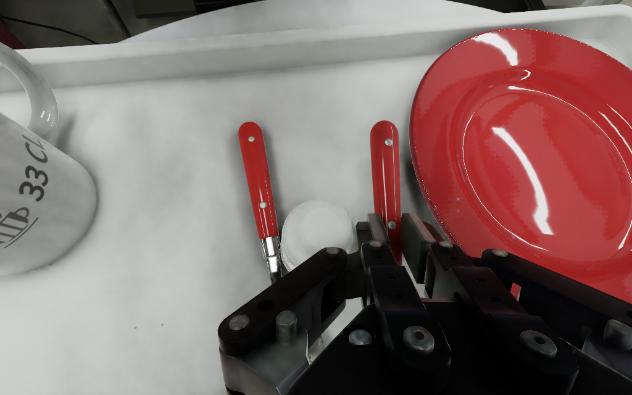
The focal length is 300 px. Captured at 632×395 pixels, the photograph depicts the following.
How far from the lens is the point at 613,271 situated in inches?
8.53

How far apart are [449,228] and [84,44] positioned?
138.5 centimetres

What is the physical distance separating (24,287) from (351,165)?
8.80 inches

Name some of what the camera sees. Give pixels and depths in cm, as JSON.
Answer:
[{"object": "red handled utensil", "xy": [268, 239], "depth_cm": 19.5}]

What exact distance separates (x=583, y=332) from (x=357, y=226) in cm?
9.1

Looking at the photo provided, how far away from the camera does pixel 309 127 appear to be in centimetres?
23.7

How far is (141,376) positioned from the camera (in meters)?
0.171

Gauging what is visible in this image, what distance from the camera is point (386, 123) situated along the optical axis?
0.592ft

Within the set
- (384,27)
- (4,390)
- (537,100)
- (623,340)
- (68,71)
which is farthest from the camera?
(537,100)

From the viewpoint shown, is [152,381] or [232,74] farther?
[232,74]

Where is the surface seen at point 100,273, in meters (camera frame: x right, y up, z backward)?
(-0.135, -0.047, -0.185)

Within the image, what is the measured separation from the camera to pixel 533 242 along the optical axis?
0.225 m

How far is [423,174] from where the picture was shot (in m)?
0.209

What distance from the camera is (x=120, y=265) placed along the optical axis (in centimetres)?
18.8

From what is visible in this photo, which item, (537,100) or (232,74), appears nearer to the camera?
(232,74)

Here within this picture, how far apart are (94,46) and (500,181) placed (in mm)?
319

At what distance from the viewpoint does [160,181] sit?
208 millimetres

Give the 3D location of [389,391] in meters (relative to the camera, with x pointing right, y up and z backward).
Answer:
(0.016, -0.042, -0.064)
